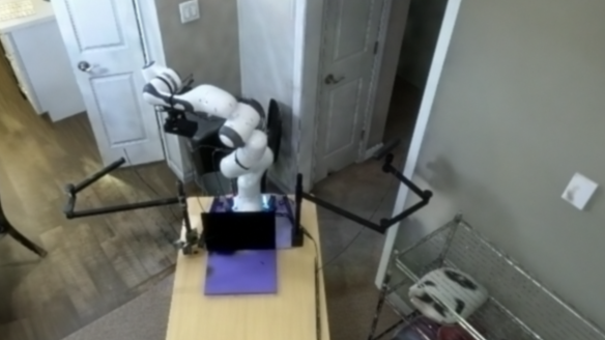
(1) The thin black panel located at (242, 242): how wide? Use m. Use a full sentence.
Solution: Edge to edge, the thin black panel located at (242, 242) spans about 0.33m.
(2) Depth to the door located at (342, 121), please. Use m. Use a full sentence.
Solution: From the lens, the door located at (342, 121) is about 3.51m away.
